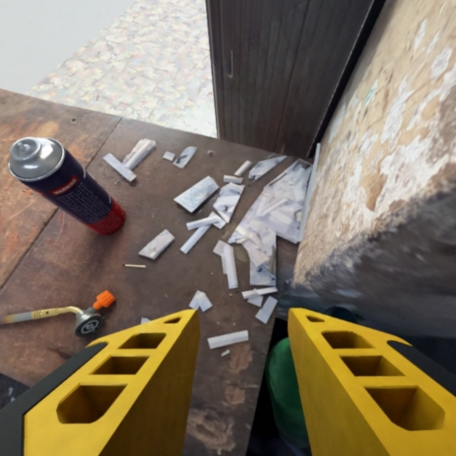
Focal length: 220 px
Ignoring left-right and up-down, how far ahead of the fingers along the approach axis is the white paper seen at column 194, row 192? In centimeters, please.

The white paper seen at column 194, row 192 lies ahead of the gripper tips, along the gripper axis, by 34.2 cm.

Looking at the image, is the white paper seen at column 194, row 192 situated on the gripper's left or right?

Relative to the end effector, the white paper seen at column 194, row 192 falls on the left.

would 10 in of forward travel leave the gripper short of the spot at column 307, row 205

Yep.

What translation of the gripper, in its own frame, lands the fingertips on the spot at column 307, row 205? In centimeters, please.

In the end effector's own frame, reaching the spot at column 307, row 205 takes a move of 12.1 cm right, 4.7 cm down and 32.1 cm forward.

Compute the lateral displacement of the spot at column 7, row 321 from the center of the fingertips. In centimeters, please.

The left-right offset of the spot at column 7, row 321 with respect to the end effector is 34.9 cm left.

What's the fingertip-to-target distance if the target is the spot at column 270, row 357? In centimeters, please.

The spot at column 270, row 357 is located 27.0 cm from the end effector's fingertips.

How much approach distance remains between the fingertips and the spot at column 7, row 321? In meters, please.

The spot at column 7, row 321 lies ahead of the gripper tips, along the gripper axis, by 0.170 m.

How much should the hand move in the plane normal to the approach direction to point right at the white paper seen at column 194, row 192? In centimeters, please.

In the gripper's frame, pointing the fingers straight at the white paper seen at column 194, row 192 calls for a shift of 8.7 cm left and 3.0 cm down.

